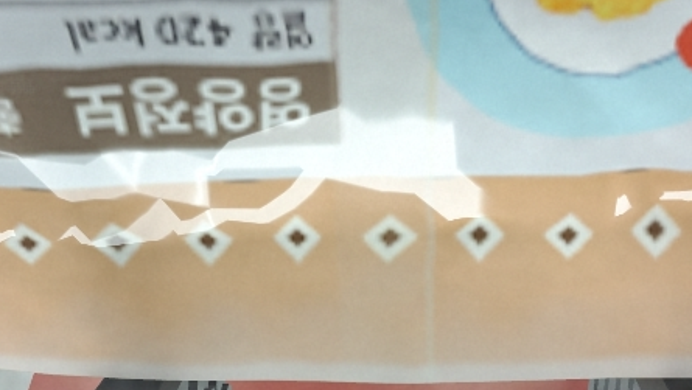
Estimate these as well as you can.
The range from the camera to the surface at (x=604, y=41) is 6.5 centimeters.
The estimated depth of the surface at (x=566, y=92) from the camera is 6.8 centimeters.
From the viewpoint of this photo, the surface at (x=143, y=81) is 6.8 centimeters away.
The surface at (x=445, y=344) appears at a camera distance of 7.7 centimeters.
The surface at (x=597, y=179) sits 7.3 centimeters from the camera.
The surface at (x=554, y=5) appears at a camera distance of 6.4 centimeters.
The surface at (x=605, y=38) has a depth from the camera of 6.5 centimeters.
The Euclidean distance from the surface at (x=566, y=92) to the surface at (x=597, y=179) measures 1.0 centimeters.
